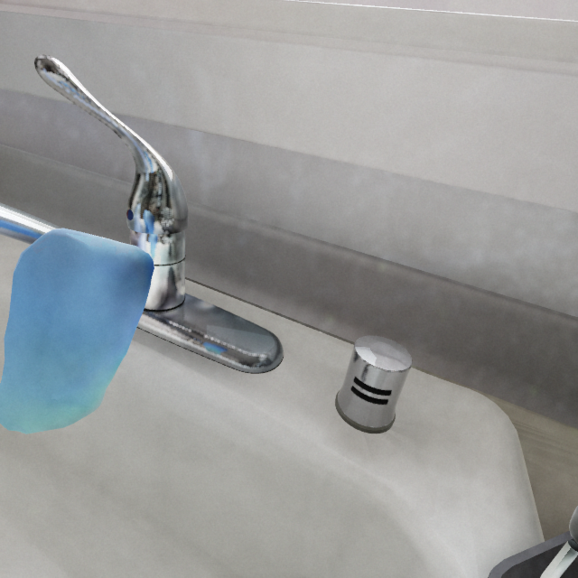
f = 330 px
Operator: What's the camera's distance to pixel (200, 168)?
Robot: Roughly 389 mm
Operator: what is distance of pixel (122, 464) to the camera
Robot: Roughly 291 mm
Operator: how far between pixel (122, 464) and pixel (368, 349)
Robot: Roughly 238 mm
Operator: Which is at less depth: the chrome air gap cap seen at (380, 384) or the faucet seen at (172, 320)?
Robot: The chrome air gap cap
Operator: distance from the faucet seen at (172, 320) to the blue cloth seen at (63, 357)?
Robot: Roughly 107 mm
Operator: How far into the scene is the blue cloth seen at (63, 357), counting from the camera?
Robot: Roughly 179 mm
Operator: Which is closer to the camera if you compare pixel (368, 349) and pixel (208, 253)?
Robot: Pixel (368, 349)
